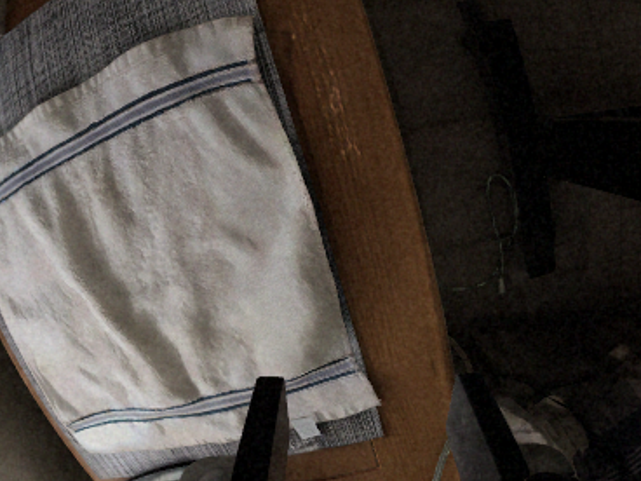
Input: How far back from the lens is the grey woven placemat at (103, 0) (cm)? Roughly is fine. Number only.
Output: 22
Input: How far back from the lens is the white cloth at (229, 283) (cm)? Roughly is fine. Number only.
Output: 27
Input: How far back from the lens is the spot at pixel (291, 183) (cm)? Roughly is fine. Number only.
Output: 25
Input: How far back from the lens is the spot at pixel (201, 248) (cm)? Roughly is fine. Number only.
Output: 26
